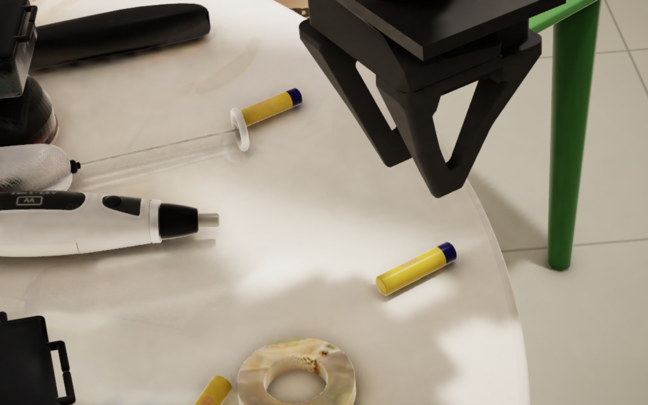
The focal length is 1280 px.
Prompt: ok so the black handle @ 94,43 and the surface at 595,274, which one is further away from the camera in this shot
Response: the surface at 595,274

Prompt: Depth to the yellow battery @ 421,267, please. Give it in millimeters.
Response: approx. 591 mm

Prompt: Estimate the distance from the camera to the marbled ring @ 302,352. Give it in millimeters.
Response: approx. 552 mm

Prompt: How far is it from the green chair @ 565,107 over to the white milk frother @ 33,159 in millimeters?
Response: approx. 951 mm

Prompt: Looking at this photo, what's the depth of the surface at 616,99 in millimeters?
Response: approx. 1945 mm

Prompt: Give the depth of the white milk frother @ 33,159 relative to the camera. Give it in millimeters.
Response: approx. 642 mm

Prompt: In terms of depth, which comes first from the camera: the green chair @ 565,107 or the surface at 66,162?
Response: the surface at 66,162

